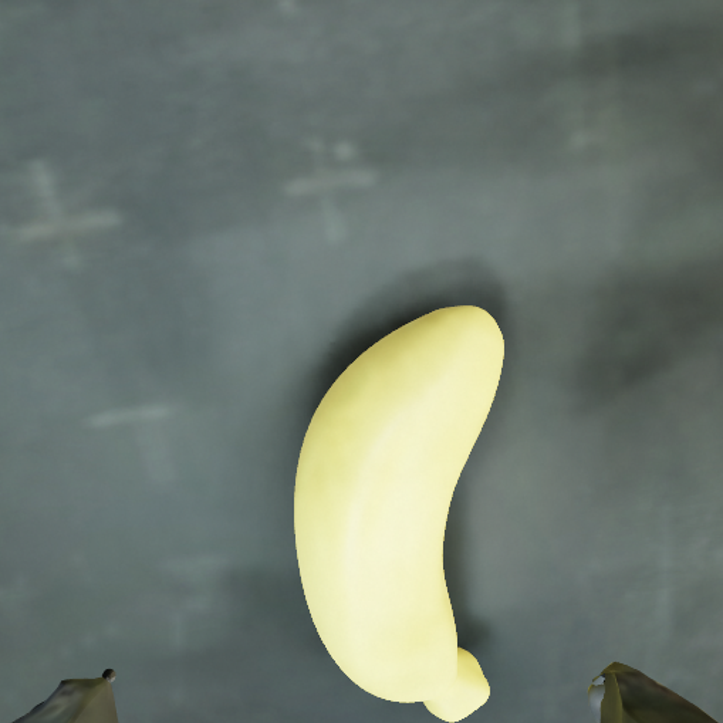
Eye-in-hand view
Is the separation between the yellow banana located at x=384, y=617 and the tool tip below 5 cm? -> yes
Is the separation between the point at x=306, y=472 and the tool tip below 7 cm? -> yes
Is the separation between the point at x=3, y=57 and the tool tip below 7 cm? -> no
